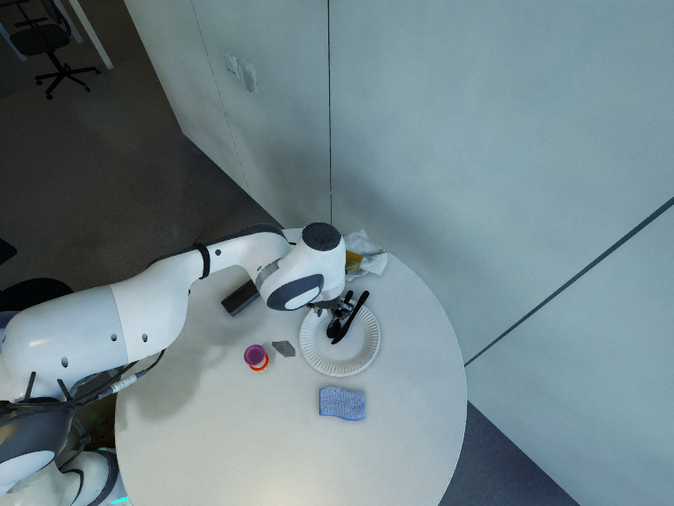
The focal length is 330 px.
Which of these two is further from the camera: the black block, the blue sponge? Farther: the black block
In this picture, how far from the camera is the plate at pixel (362, 334)? Roughly 92.9 centimetres.
How long is the blue sponge? 11.3 centimetres, roughly.
